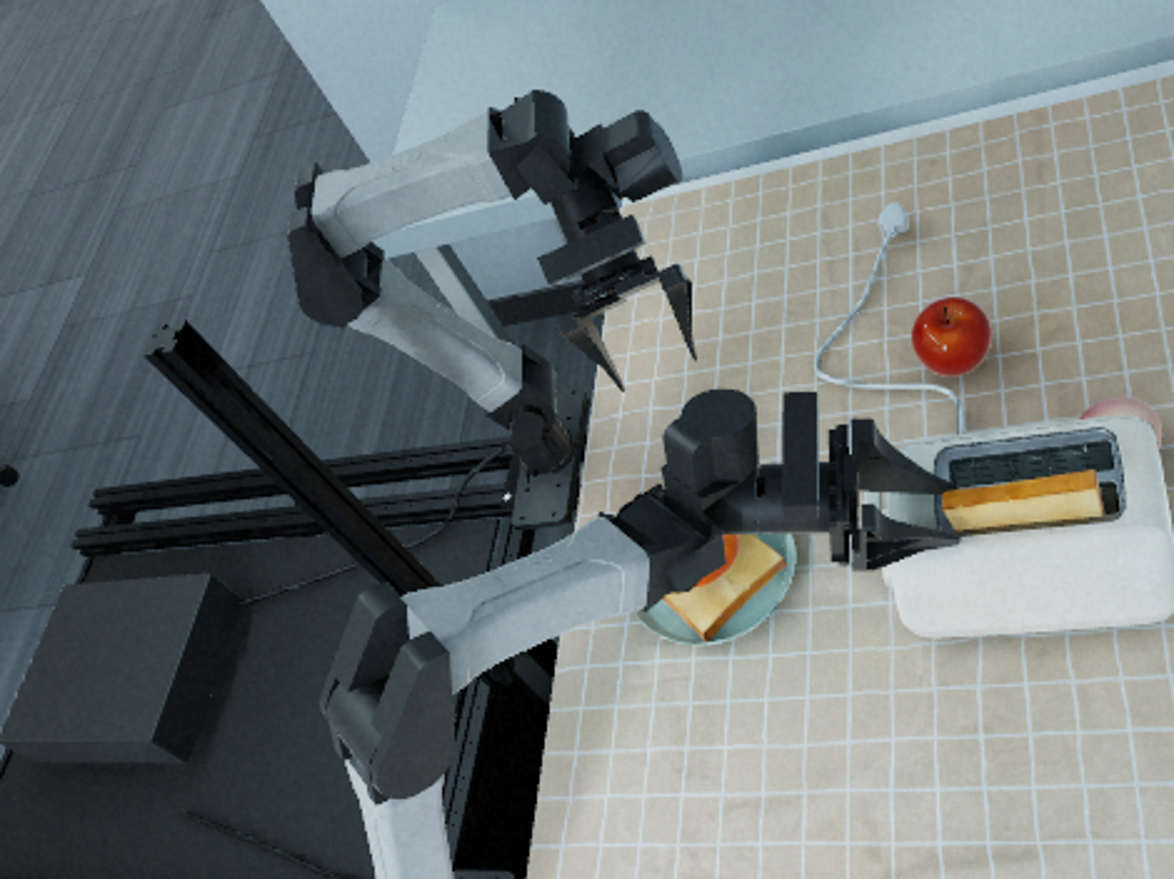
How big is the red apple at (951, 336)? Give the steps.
Physical size ~ 8.1 cm
Edge pixels: (951, 297), (951, 377)
Apparent size = 377 - 297 = 80 px
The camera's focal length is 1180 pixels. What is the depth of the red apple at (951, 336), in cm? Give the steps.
Depth = focal length * physical size / apparent size = 1180 * 8.1 / 80 = 119.5 cm
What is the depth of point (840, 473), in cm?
88.7
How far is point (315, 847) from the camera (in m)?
1.296
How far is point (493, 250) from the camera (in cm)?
256.0
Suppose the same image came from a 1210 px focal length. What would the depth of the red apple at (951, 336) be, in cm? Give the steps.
Depth = focal length * physical size / apparent size = 1210 * 8.1 / 80 = 122.5 cm
